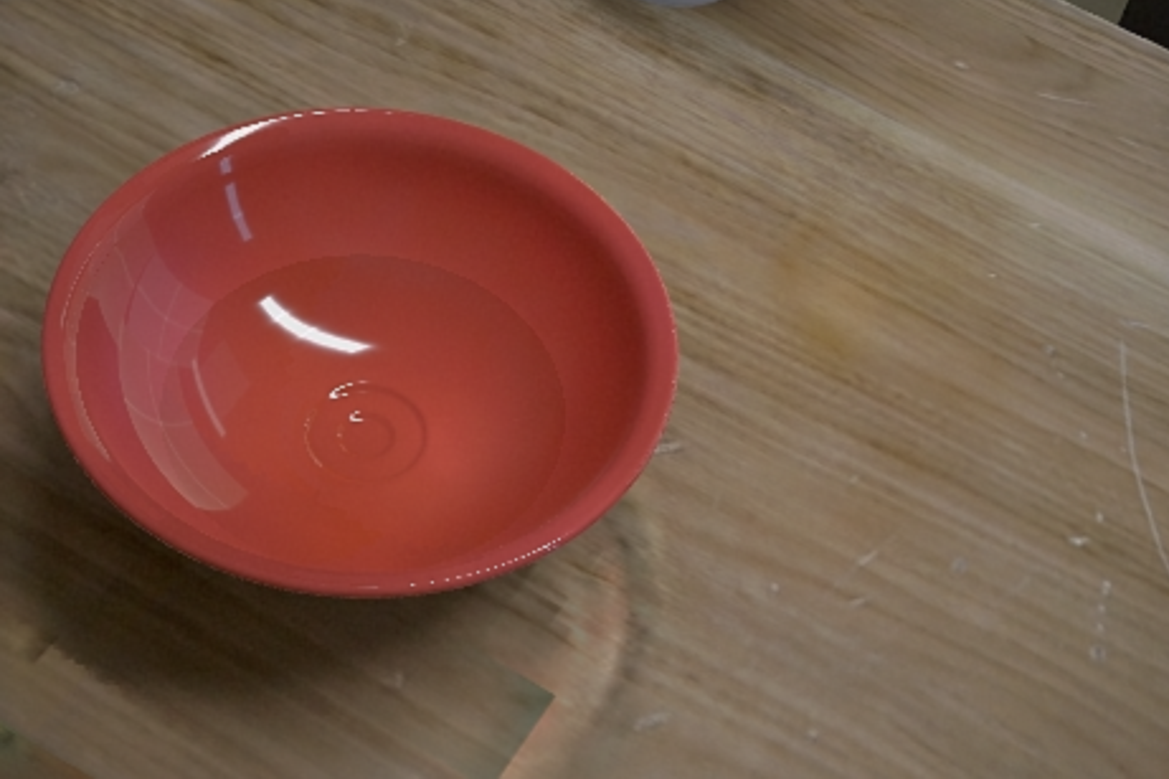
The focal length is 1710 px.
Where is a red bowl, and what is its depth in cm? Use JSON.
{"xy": [381, 280], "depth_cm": 50.9}
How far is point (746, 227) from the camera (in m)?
0.569
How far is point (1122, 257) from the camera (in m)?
0.587
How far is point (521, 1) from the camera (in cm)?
62.3
